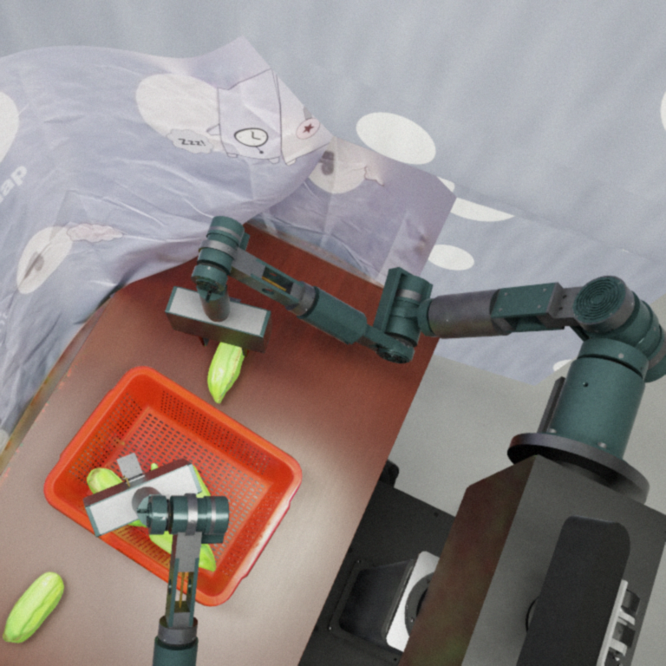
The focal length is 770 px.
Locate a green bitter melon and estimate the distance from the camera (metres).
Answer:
[45,602], 1.224 metres

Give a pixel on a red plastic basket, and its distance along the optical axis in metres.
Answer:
(208, 585), 1.239 metres

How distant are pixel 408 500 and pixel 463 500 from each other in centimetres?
81.0

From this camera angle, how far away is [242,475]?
135.7 centimetres

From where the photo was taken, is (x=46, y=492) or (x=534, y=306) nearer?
(x=534, y=306)

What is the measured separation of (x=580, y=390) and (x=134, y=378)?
0.72m

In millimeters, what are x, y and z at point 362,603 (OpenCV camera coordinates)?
(59, 535, 1530)

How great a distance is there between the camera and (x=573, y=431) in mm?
911

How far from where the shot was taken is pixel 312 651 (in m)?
1.72

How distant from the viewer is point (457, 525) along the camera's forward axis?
1034mm

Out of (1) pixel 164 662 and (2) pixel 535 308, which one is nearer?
(1) pixel 164 662

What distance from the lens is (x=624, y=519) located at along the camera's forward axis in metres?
0.82

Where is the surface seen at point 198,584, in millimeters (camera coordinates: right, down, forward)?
(-212, 394, 1217)

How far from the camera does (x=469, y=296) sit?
110.5 cm

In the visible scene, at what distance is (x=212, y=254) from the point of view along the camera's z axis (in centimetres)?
101.1

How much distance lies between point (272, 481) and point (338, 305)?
15.31 inches

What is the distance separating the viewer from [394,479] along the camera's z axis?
201.1cm

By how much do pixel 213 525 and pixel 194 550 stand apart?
0.04 meters

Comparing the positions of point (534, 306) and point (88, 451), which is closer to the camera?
point (534, 306)
